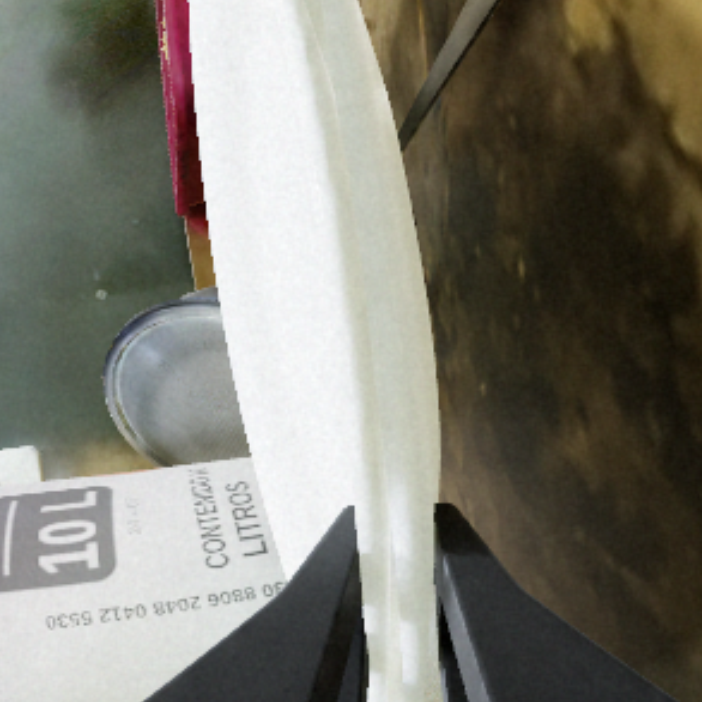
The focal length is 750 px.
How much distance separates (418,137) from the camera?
0.255 m

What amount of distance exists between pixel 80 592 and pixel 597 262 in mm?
239

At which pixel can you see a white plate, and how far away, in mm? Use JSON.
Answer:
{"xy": [331, 410], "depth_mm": 170}

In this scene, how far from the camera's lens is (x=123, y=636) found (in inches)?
10.87

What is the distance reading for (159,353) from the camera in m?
0.419

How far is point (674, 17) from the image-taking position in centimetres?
11.9

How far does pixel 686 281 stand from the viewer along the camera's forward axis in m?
0.132

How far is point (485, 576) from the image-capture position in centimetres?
8.3

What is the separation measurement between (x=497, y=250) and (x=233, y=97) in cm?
9.6

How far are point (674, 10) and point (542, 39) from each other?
50 mm

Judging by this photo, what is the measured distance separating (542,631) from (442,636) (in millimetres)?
37

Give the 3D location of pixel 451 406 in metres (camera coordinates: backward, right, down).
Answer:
(-0.269, 0.036, 0.020)

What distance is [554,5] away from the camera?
156 mm

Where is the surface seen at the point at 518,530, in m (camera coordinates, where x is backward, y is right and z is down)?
(-0.229, 0.053, 0.058)

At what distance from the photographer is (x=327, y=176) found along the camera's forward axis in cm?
7.8
